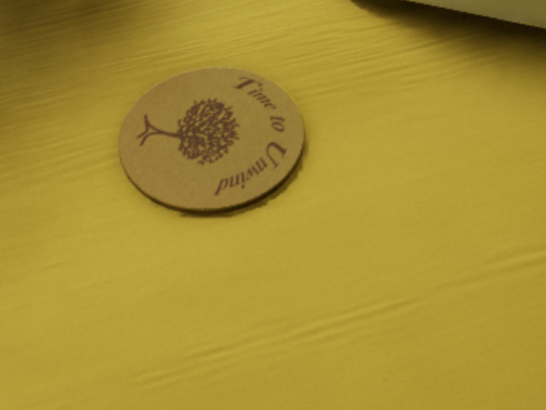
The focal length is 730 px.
Input: Tell me the distance between the camera and the brown coaster near (195,128).
A: 4.1 inches
B: 7.9 inches
C: 2.1 inches
D: 15.1 inches
Output: D
Input: How far from the camera would you say the point at (116,25) is?
A: 36.4 inches
B: 17.3 inches
C: 76.6 inches
Output: B
Input: How far are the point at (28,82) and the brown coaster near (195,128) from each other?
A: 8.9 inches
B: 4.2 inches
Output: B
